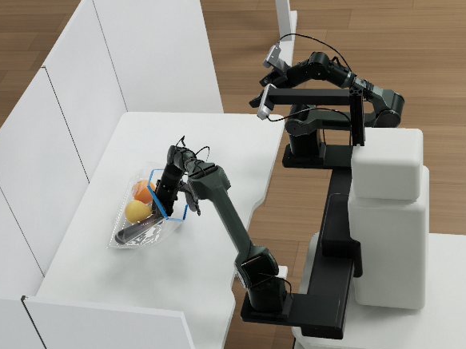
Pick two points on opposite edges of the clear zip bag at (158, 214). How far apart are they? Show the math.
Physical size ~ 20.7 cm
Edges: (121, 202), (182, 222)
Size in the image = sqrt((182 - 121)**2 + (222 - 202)**2) = 64 px
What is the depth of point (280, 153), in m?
3.904
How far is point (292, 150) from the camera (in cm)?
266.2
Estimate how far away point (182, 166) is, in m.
2.432
